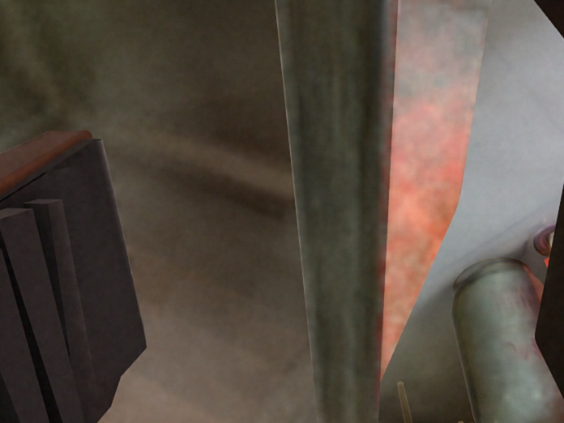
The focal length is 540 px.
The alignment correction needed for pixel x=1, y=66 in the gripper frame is 8.1 in to the left and 0.8 in down.
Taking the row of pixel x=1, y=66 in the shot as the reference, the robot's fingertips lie below it.
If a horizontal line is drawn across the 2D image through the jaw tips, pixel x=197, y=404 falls below it.
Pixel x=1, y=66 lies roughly 13.4 in from the fingertips.
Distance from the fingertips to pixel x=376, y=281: 0.4 in.
